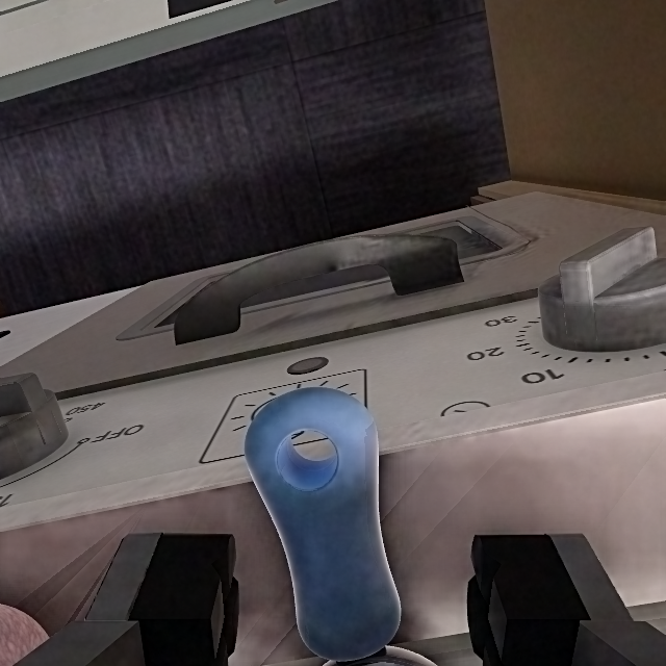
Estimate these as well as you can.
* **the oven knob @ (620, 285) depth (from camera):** 15.6 centimetres
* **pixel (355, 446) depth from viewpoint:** 9.9 centimetres
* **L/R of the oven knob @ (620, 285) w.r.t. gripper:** right
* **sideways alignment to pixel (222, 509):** 2.4 centimetres to the left
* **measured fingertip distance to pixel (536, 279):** 16.3 centimetres
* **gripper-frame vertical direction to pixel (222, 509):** down
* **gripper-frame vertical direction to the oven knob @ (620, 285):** up
